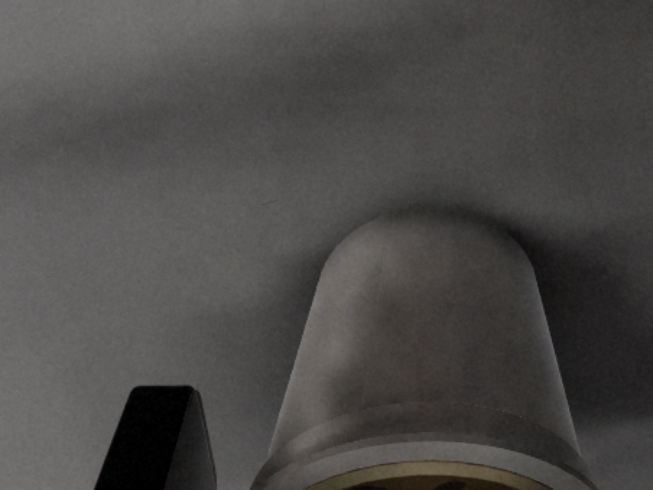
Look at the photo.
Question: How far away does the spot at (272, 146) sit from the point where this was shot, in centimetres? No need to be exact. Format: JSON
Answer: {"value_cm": 11}

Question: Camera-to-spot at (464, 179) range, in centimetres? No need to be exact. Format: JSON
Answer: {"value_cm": 11}

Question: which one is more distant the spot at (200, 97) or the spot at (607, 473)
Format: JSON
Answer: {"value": "spot at (607, 473)"}

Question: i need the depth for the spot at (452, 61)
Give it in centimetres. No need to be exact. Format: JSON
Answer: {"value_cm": 10}

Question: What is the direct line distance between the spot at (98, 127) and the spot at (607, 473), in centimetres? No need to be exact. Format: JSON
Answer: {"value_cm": 12}

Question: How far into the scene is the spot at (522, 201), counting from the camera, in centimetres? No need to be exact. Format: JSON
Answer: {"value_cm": 12}

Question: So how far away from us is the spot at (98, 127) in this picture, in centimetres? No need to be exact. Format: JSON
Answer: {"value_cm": 11}

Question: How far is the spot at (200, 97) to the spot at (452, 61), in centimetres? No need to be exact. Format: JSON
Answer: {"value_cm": 3}

